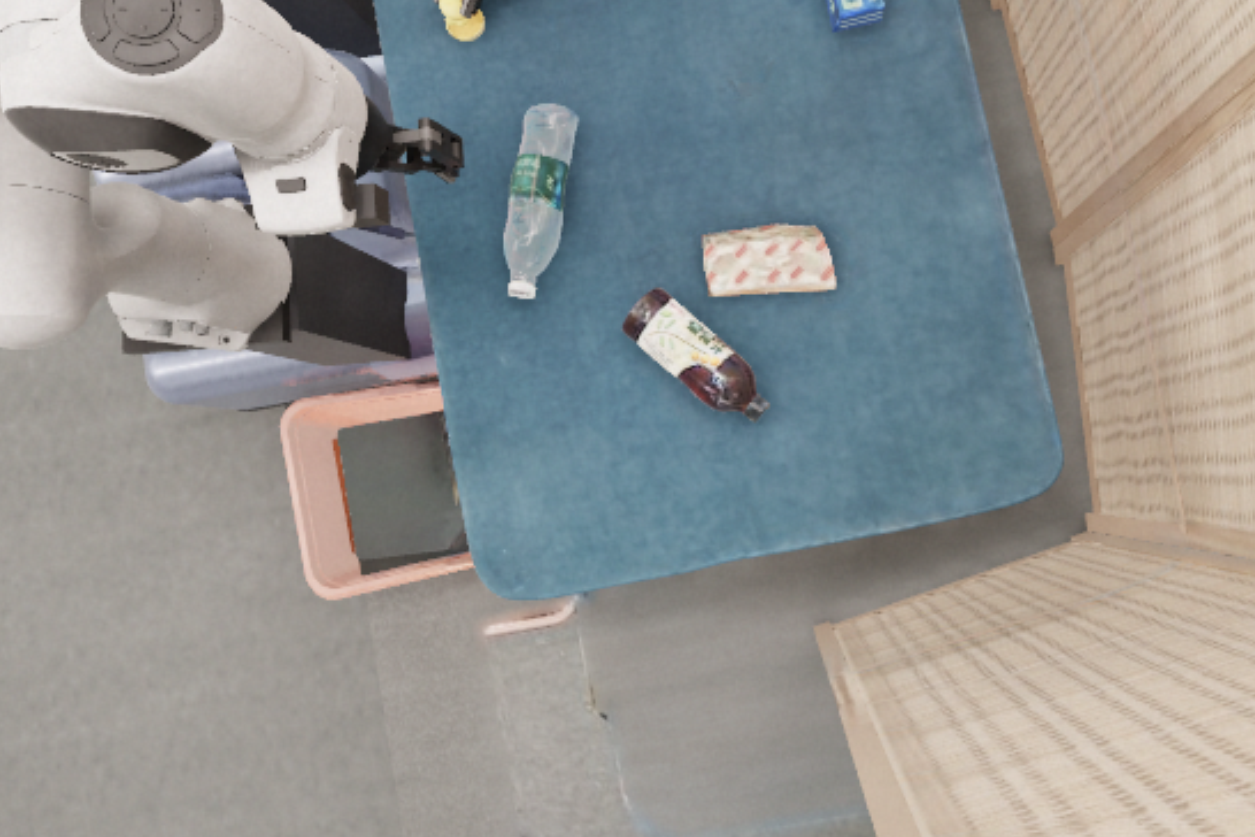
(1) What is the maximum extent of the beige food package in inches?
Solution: 5.8 inches.
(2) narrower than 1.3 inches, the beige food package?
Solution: No.
